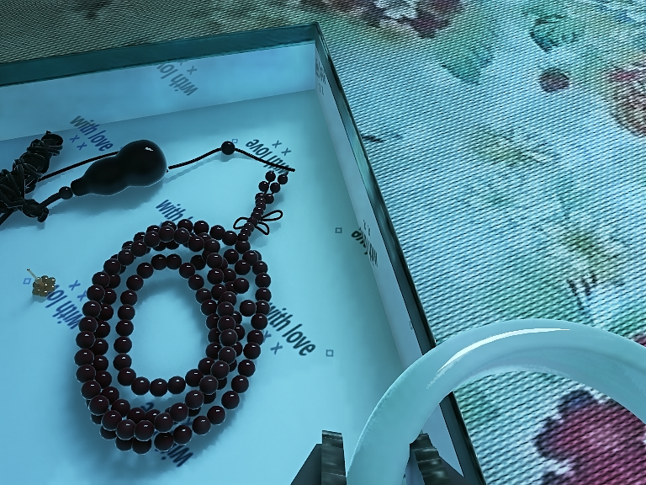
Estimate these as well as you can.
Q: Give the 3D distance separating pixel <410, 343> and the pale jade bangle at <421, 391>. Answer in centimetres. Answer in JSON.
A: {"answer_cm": 8.6}
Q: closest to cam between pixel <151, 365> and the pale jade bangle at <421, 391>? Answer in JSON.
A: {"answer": "pale jade bangle at <421, 391>"}
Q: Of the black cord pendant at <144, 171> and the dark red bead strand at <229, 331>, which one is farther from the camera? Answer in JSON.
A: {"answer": "black cord pendant"}
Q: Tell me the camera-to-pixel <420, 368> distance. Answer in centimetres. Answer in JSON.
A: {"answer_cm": 9.3}
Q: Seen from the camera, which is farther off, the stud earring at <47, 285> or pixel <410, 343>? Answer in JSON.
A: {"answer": "stud earring at <47, 285>"}
